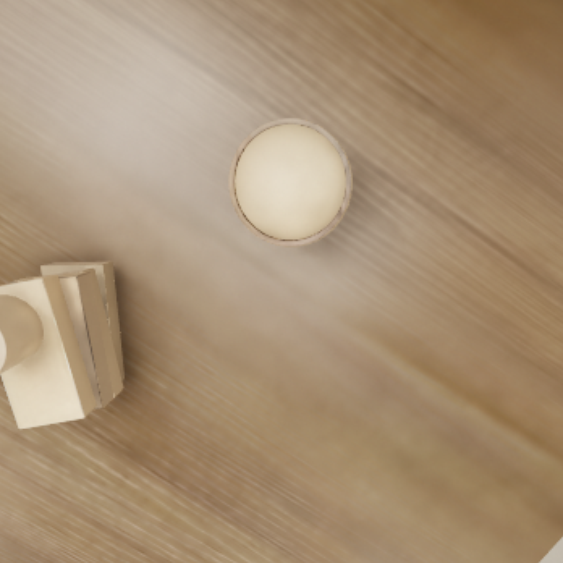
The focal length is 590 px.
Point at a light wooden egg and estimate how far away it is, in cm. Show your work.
Pixel: (306, 172)
Edges: (290, 124), (290, 239)
Size in the image = 239 - 124 = 115 px
True size ~ 4.0 cm
Distance from the camera = focal length * true size / size in the image = 590 * 4.0 / 115 = 20.5 cm
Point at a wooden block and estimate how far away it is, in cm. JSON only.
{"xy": [38, 397], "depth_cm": 24.5}
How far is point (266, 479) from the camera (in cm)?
31.7
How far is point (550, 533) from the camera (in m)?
0.321
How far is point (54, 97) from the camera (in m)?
0.270
